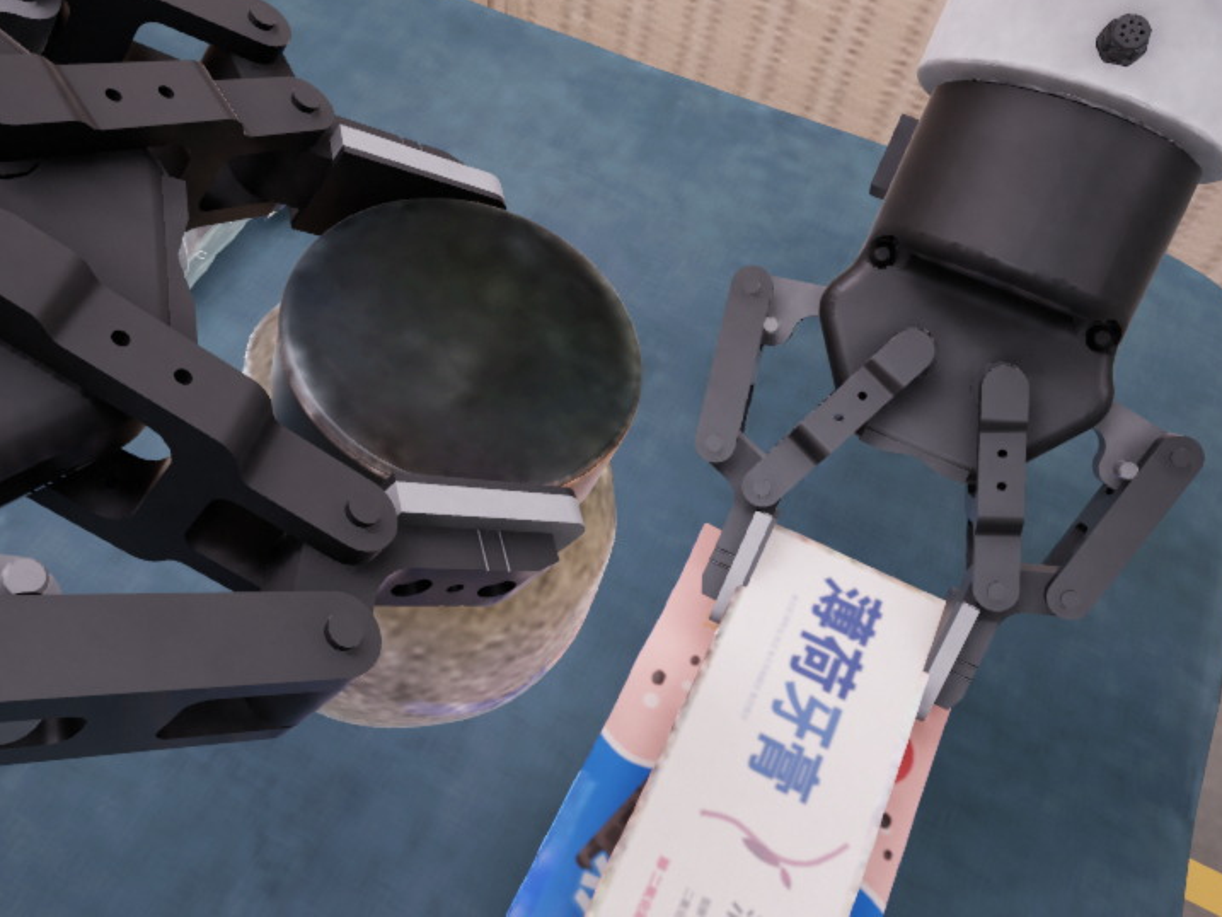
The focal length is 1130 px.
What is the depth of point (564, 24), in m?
1.213
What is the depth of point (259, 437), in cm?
15.3
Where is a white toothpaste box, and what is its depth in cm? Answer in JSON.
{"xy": [762, 743], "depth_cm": 31.0}
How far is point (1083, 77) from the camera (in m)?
0.275
